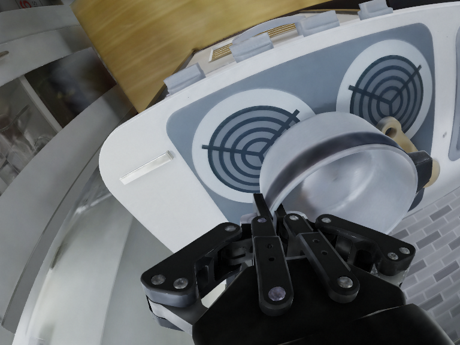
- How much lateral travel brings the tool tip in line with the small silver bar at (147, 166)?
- left 9.7 cm
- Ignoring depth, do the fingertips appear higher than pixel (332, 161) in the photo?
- no
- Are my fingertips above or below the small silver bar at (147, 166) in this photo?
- below
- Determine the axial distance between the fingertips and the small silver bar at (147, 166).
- 3.9 cm
